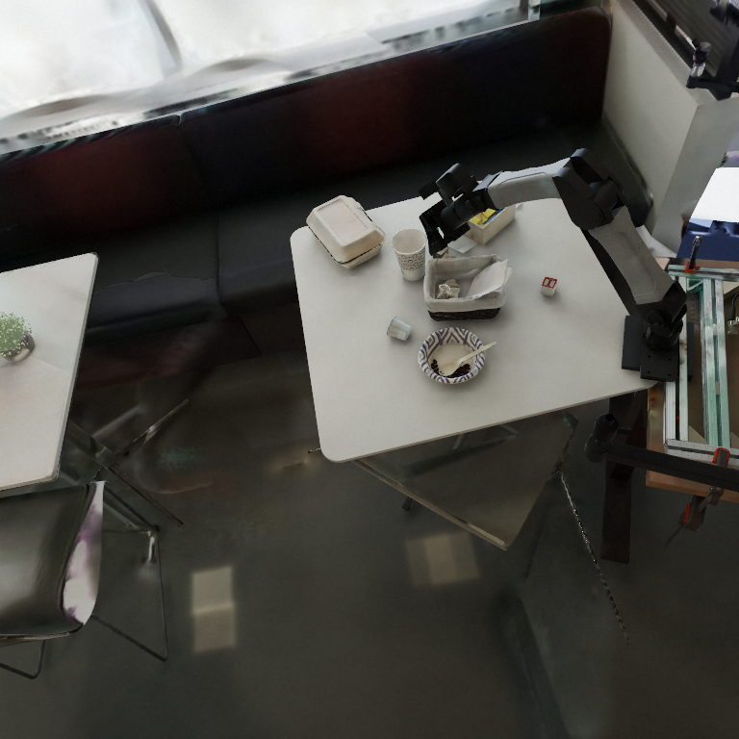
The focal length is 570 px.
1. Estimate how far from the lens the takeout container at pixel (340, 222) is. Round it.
approximately 1.5 metres
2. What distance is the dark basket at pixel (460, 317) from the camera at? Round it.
approximately 1.4 metres
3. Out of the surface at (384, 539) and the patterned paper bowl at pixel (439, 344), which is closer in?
the patterned paper bowl at pixel (439, 344)
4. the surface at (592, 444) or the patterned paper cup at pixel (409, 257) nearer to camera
the surface at (592, 444)
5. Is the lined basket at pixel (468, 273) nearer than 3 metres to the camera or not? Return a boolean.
true
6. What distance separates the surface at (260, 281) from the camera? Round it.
approximately 1.9 metres
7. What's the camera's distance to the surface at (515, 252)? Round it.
approximately 1.5 metres
